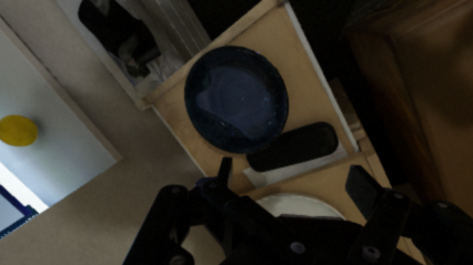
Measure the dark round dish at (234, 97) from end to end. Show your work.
Actual size: about 18.7 cm
Opposite edges: (236, 45), (236, 153)
Size in the image = 153 - 45 = 108 px
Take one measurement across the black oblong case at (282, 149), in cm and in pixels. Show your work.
Actual size: about 17.9 cm
Opposite edges: (246, 160), (336, 134)
Size in the image = sqrt((336 - 246)^2 + (160 - 134)^2) = 94 px
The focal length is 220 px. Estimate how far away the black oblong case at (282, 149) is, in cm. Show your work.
Distance = focal length * actual size / size in the image = 220 * 17.9 / 94 = 41.9 cm
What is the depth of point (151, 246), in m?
0.078
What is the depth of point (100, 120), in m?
0.512
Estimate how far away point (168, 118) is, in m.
0.500
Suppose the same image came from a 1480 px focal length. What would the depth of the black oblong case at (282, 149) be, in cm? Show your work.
Distance = focal length * actual size / size in the image = 1480 * 17.9 / 94 = 281.8 cm
